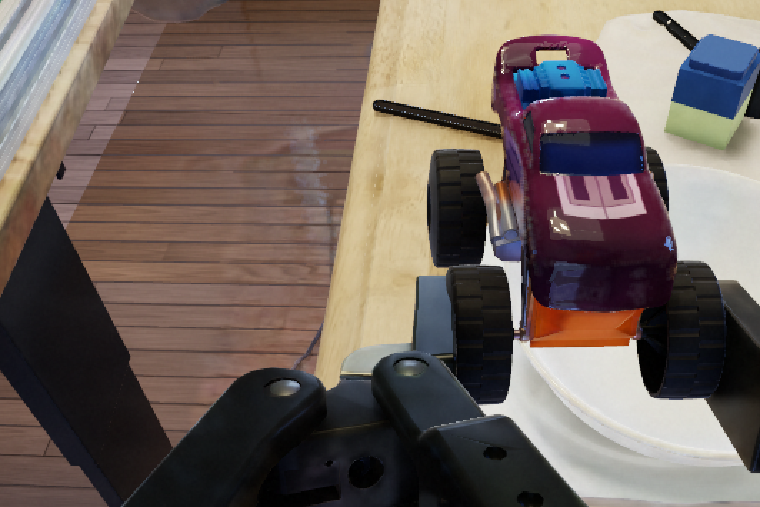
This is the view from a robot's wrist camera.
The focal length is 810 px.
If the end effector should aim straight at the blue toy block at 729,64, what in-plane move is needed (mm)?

117 mm to the right and 18 mm up

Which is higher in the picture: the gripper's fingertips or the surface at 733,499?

the gripper's fingertips

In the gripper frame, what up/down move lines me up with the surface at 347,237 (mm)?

59 mm down

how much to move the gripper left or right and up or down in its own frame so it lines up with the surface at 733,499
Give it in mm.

74 mm to the right and 97 mm down

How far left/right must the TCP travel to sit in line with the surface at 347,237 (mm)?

66 mm to the left

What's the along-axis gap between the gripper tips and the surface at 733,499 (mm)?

65 mm

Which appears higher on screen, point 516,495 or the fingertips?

the fingertips

